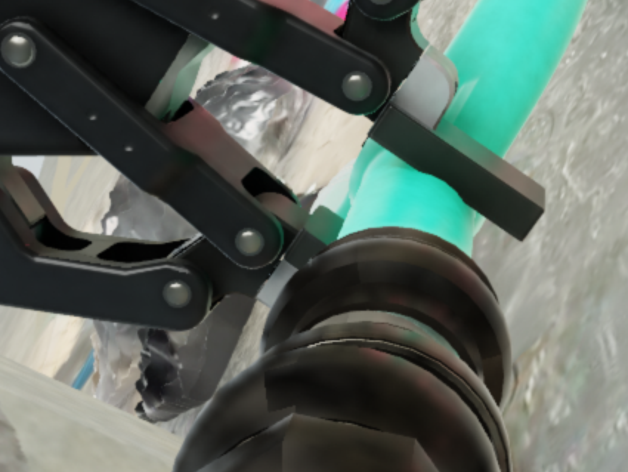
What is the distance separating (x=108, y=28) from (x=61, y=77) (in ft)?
0.04

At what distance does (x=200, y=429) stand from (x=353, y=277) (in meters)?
0.05

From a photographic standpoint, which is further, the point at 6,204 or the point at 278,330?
the point at 6,204

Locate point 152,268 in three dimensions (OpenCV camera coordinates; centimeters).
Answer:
(-3.2, 0.7, 29.0)

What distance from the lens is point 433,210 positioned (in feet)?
0.84

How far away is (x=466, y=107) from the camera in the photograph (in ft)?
1.02

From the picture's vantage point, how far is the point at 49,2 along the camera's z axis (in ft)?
0.93

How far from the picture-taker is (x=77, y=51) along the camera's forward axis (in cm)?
28.3

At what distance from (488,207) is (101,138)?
77 mm

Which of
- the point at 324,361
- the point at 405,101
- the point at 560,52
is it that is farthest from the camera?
the point at 560,52

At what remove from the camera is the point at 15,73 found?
0.28 metres

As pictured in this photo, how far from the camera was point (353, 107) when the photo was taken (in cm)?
27.5

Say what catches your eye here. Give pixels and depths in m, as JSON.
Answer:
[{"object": "black headset cup", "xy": [469, 311], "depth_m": 0.205}]

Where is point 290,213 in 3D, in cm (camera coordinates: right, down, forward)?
(-0.5, -0.5, 29.6)

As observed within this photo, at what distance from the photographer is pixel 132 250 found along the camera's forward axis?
0.31m

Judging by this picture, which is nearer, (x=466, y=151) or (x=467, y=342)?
(x=467, y=342)

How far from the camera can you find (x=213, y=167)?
285mm

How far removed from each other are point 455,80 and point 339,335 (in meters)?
0.12
